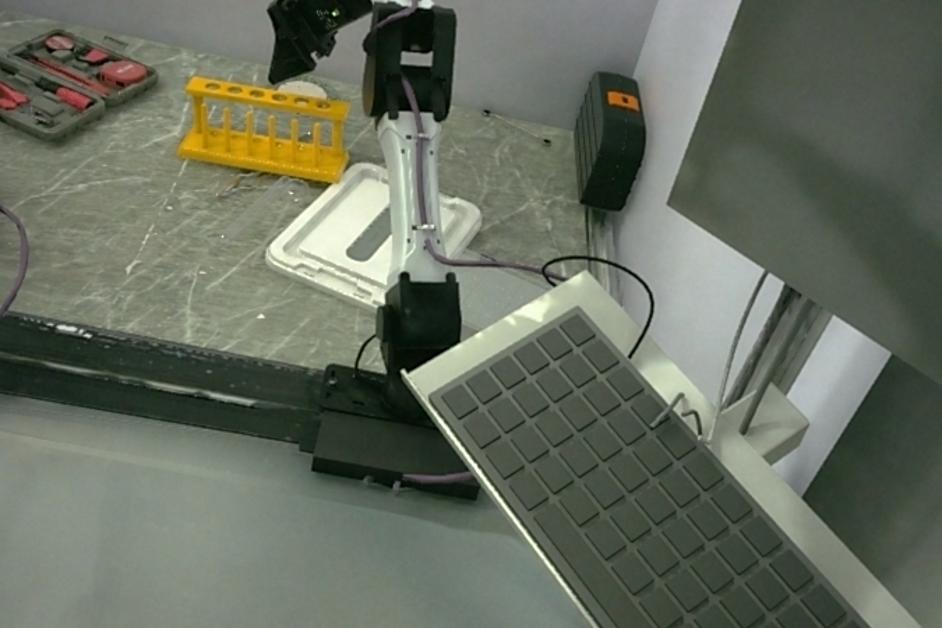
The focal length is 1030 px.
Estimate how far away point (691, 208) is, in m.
0.651
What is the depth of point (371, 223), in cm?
143.6
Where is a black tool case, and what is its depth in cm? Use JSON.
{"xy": [610, 147], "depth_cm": 153.1}
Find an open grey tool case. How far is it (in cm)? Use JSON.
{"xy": [56, 106], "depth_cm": 148.6}
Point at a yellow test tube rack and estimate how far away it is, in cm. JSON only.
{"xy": [288, 155], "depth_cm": 150.3}
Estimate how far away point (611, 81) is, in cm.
164.3
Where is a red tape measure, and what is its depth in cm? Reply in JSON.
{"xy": [112, 73], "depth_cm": 156.8}
